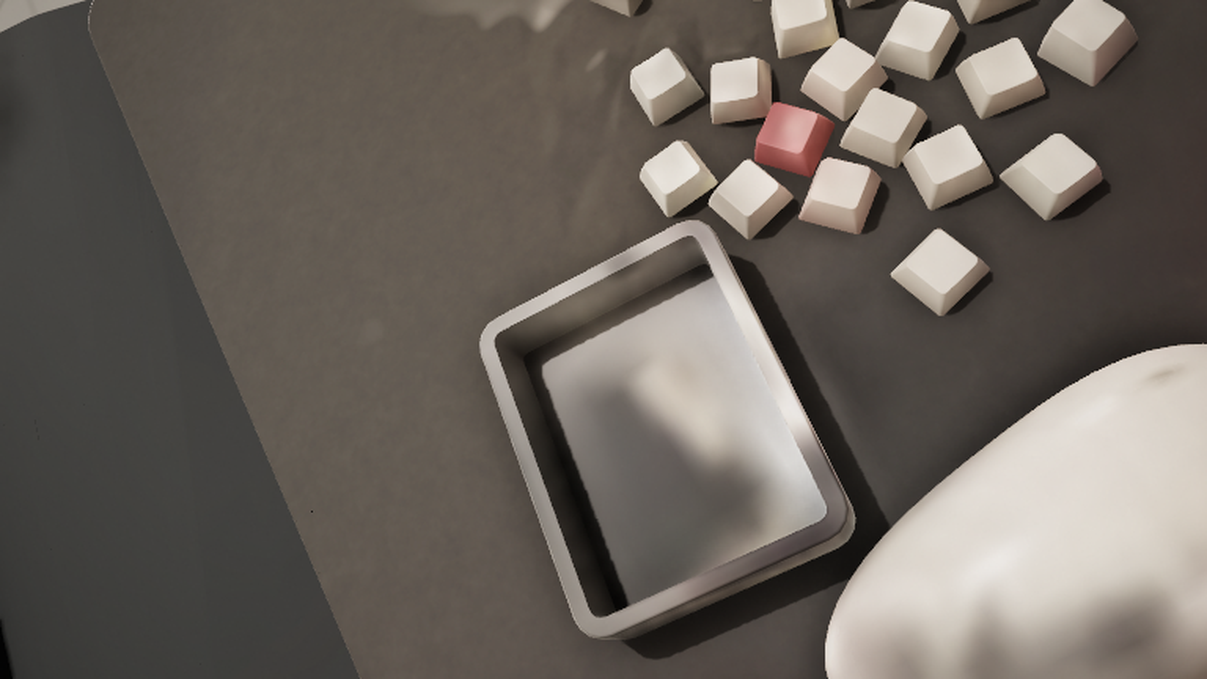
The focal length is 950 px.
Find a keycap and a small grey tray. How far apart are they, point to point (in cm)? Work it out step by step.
Keycap: at (750, 201), depth ~ 27.1 cm
Small grey tray: at (620, 396), depth ~ 27.5 cm
Offset in the image plane ~ 6.7 cm
Depth offset = 27.5 - 27.1 = 0.4 cm
Total distance = sqrt(offset in the image plane**2 + depth offset**2) = sqrt(6.7**2 + 0.4**2) = 6.7 cm
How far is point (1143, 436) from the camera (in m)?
0.201
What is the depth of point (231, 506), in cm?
31.5
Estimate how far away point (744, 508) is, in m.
0.254
